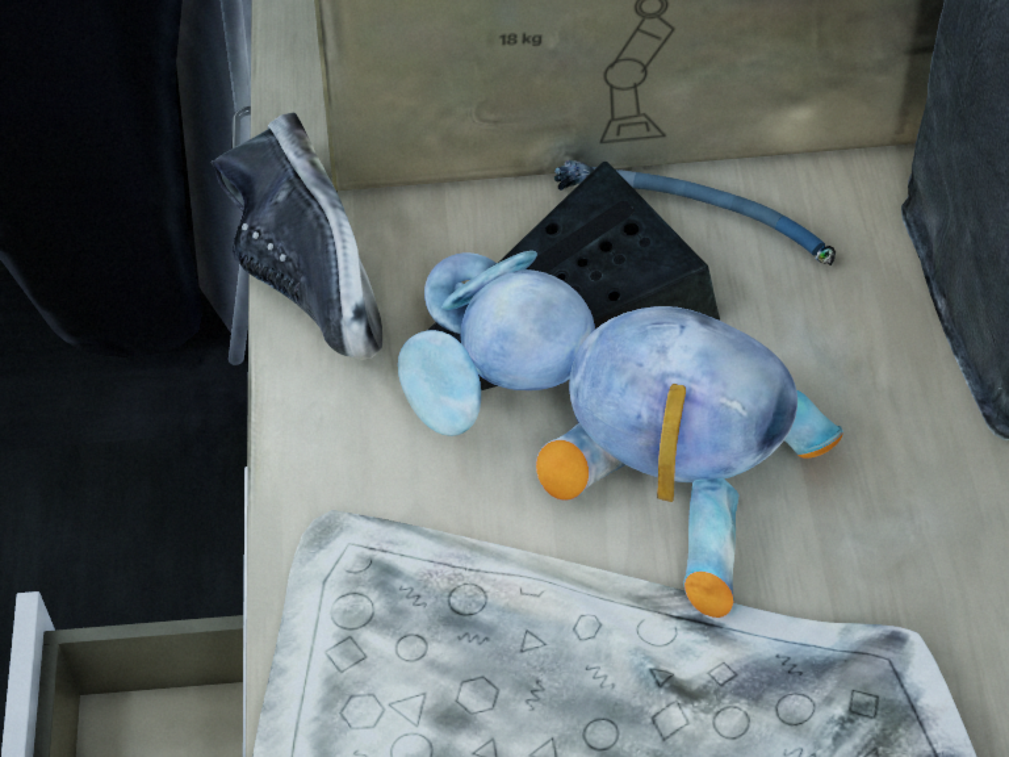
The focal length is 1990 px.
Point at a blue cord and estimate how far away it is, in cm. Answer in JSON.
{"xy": [640, 180], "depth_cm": 152.2}
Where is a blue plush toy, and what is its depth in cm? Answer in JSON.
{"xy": [664, 423], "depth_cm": 124.1}
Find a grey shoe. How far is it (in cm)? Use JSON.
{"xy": [268, 180], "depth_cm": 146.8}
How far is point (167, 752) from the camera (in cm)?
157.4
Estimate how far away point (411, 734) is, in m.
1.244
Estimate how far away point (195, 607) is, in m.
2.341
